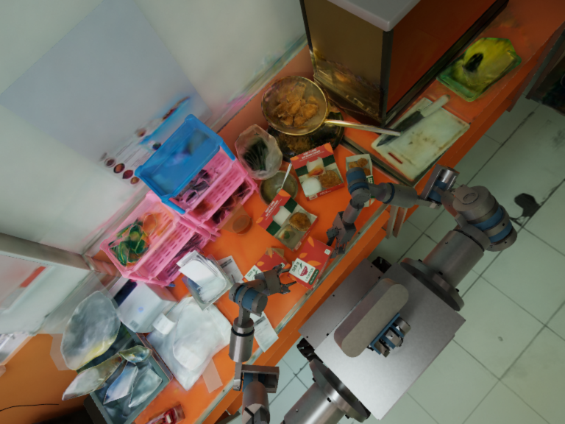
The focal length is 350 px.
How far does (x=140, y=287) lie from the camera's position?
4.602ft

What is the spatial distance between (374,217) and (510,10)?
1.20 meters

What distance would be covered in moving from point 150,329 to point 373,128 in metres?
1.24

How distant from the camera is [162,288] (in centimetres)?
150.4

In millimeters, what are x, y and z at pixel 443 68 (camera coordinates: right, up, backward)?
(727, 650, -1561)

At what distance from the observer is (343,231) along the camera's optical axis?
116.9cm

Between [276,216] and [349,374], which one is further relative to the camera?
[276,216]

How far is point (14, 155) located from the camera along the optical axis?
1.01m

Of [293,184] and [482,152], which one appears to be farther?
[482,152]

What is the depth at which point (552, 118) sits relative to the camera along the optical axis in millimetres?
2273

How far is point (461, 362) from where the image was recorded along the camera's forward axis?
6.409ft

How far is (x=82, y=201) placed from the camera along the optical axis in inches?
50.62

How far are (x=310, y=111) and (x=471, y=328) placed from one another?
5.066ft

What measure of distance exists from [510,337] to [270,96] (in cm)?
185.8

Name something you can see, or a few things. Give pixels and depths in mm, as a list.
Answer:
- white cutting board (414, 152): 1492 mm
- small translucent strip (209, 371): 1398 mm
- meal box (314, 156): 1467 mm
- plastic basket rack (184, 152): 1268 mm

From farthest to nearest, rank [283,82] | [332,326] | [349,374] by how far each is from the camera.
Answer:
[332,326] → [283,82] → [349,374]

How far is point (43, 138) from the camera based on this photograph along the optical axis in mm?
1039

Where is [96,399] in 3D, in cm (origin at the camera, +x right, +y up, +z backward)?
(-74.0, -74.6, -137.4)
